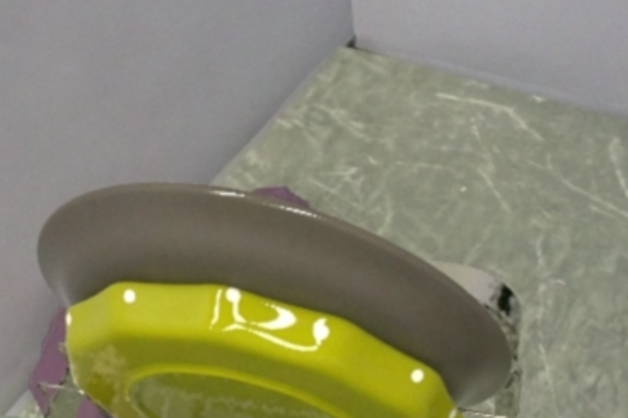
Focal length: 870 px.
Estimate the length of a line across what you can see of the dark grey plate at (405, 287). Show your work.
Physical size ≈ 20.1 cm
Edges: (44, 222), (506, 337)
Apparent size = √((506 − 44)² + (337 − 222)²) = 476 px
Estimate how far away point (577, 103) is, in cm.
110.9
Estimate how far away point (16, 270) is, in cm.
91.0
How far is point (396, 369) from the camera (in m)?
0.356
